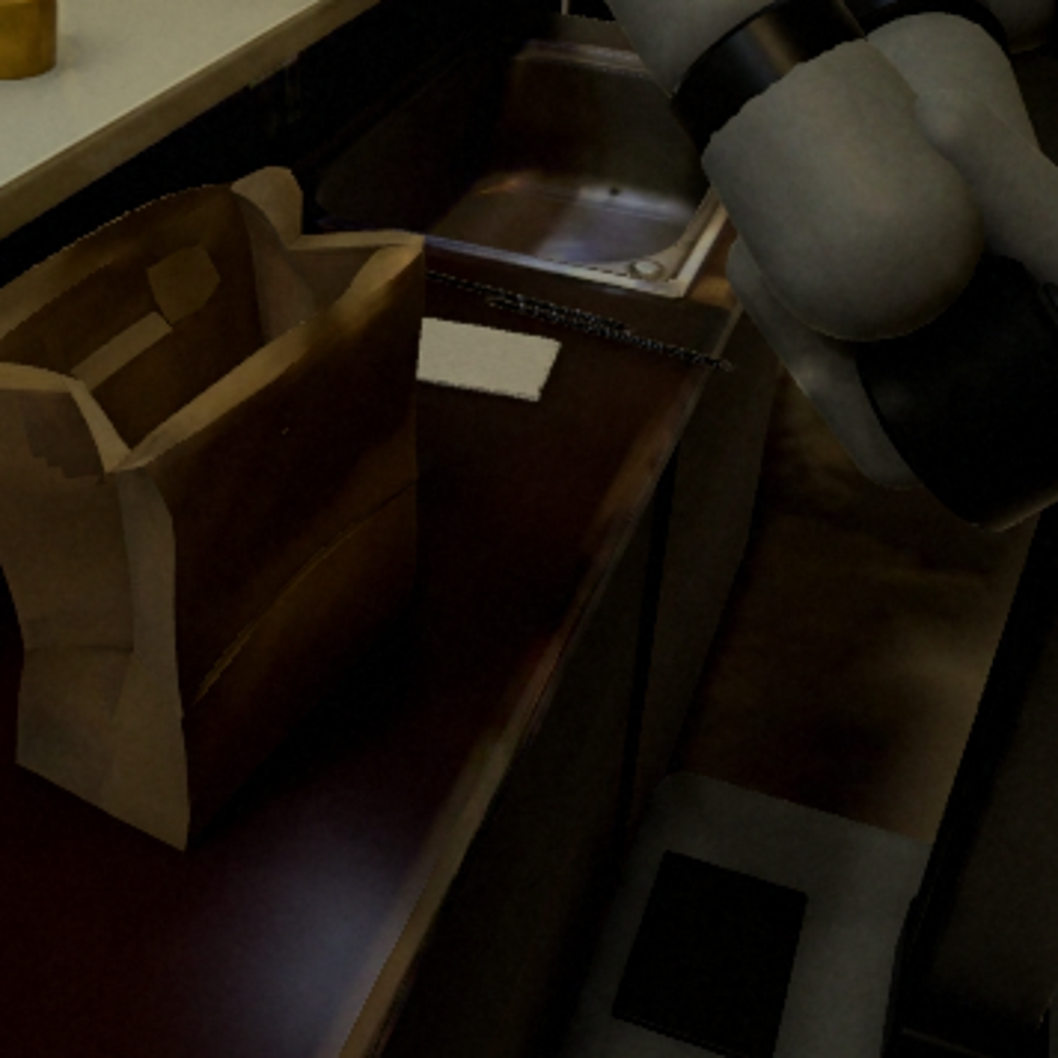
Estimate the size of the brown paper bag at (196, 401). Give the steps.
Physical size: about 28.7 cm
Edges: (149, 202), (278, 745)
Size in pixels = sqrt((278 - 149)^2 + (745 - 202)^2) = 558 px
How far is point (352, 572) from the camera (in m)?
0.738
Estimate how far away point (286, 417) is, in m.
0.604
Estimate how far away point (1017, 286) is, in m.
0.413
